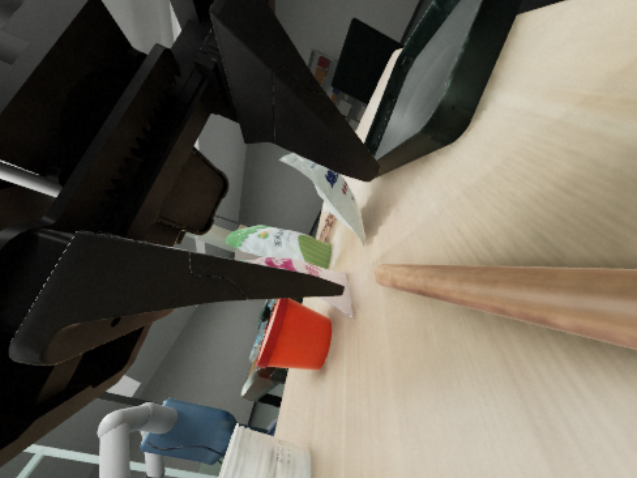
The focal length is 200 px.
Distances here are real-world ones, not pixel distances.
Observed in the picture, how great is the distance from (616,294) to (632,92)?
106 mm

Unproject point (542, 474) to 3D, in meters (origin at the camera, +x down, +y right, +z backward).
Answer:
(0.092, 0.088, -0.076)

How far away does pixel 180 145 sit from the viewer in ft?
0.246

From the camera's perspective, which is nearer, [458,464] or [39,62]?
[39,62]

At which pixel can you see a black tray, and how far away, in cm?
(457, 62), 17.6 cm

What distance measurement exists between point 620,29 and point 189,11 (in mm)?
212

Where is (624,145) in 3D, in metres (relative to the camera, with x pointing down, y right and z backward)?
(-0.041, 0.136, -0.088)

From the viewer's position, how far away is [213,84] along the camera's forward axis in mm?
80

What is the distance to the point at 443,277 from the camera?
0.123 metres

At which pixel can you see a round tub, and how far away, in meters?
(294, 348), 0.297 meters

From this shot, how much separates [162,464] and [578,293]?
6.586ft

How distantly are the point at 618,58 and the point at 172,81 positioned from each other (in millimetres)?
210

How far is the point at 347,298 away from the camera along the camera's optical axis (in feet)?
0.996

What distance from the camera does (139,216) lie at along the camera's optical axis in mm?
67

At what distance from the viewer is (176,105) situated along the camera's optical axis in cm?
7.4

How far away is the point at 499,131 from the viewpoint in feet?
0.506

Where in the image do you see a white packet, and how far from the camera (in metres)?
(340, 192), 0.305 metres

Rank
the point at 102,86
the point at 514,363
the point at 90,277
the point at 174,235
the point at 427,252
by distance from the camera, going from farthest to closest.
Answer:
the point at 427,252 > the point at 174,235 > the point at 514,363 > the point at 102,86 > the point at 90,277

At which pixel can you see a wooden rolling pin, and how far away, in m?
(620, 321), 0.059 m

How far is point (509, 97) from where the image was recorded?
157 mm

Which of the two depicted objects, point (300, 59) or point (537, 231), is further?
point (537, 231)
